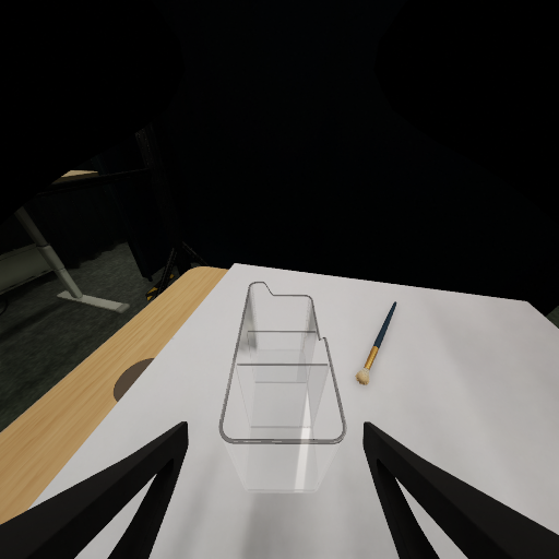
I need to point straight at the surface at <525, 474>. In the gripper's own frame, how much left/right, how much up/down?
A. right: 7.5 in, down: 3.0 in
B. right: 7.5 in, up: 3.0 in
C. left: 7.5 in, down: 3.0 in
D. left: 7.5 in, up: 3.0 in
A. right: 7.5 in, down: 3.0 in
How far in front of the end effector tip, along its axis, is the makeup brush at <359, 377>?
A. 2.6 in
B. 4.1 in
B. 4.1 in
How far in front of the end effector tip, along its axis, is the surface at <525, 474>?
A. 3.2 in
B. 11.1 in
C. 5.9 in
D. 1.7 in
D. 1.7 in
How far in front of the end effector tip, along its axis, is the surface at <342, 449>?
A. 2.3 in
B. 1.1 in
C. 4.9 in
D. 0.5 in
A. 2.3 in
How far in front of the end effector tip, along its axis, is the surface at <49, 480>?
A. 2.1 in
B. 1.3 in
A. 2.1 in
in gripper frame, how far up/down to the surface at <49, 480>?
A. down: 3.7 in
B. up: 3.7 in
A. down: 3.7 in
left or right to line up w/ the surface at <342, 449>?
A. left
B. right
B. right
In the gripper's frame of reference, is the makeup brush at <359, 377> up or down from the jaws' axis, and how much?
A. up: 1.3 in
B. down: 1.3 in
B. down: 1.3 in
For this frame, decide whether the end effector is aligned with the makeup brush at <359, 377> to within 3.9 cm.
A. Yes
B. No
B. No
